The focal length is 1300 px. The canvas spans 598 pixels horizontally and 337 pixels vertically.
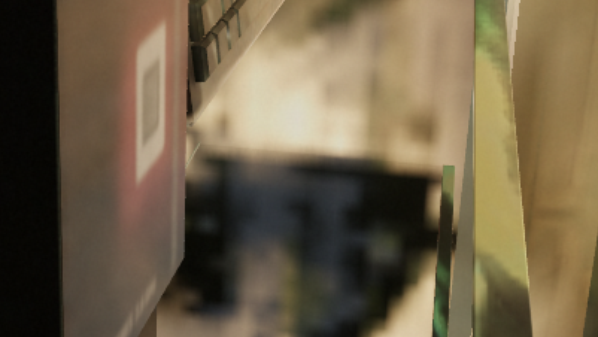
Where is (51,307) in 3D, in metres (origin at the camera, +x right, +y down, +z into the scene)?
(-0.062, 0.035, 0.329)

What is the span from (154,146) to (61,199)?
0.087 metres

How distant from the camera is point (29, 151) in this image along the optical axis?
31.4cm

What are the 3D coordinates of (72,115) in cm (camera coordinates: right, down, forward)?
(-5.5, -1.3, 32.0)

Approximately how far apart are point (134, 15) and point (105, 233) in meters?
0.061

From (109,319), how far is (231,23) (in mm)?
283

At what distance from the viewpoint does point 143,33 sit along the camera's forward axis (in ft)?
1.239

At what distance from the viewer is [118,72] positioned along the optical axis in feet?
1.168

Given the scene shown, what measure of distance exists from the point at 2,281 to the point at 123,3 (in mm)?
81

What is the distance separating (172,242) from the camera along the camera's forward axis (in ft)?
1.448

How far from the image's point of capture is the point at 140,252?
0.401 meters

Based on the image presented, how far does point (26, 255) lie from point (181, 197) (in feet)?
0.414

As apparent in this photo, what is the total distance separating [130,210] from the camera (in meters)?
0.383

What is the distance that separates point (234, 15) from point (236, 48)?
3.3 cm

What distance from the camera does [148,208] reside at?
404 millimetres

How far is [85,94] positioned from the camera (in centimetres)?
32.9

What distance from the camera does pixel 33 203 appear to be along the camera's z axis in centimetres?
31.9

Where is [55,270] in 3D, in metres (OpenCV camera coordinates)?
(-0.060, 0.025, 0.325)

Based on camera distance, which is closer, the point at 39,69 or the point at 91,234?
the point at 39,69
